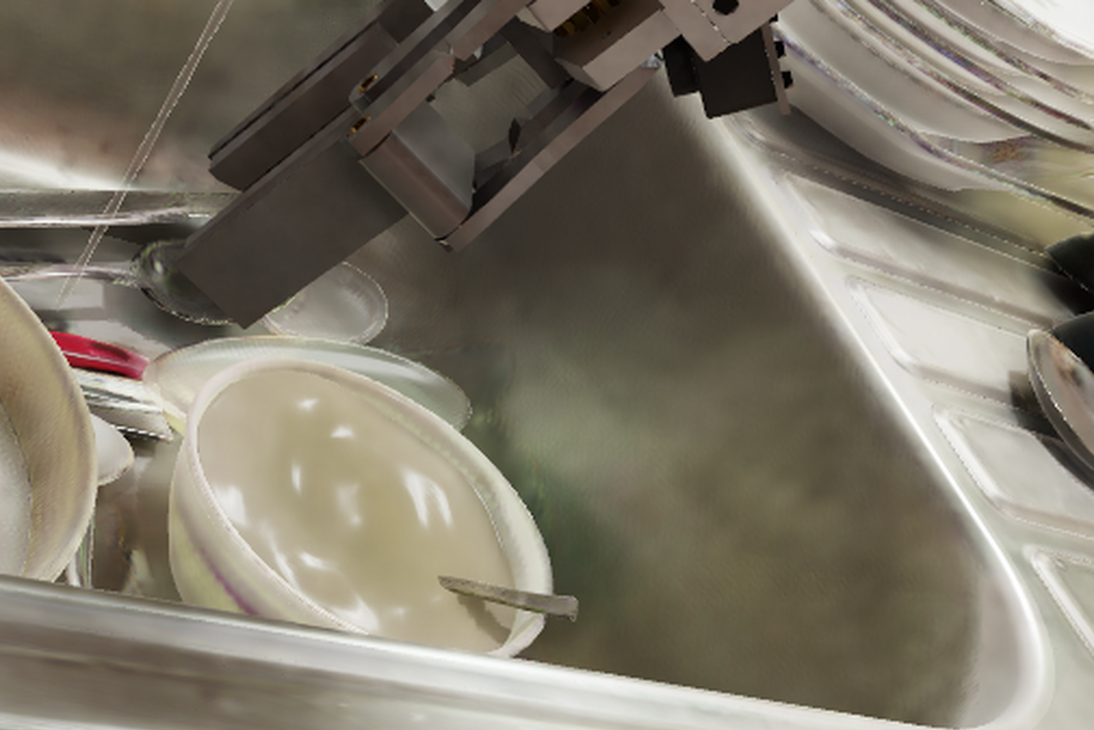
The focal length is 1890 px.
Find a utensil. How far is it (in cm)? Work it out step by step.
Position in the image: (536, 601)
Edges: (442, 585), (578, 610)
Size in pixels = √((578 − 442)² + (610 − 585)²) = 138 px
Actual size ≈ 3.9 cm
Depth = focal length × actual size ÷ size in pixels = 1890 × 3.9 ÷ 138 = 53.4 cm
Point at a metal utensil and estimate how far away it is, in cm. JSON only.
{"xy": [100, 386], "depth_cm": 56.6}
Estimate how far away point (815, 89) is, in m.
0.629
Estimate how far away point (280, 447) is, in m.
0.529
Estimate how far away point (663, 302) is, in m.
0.589
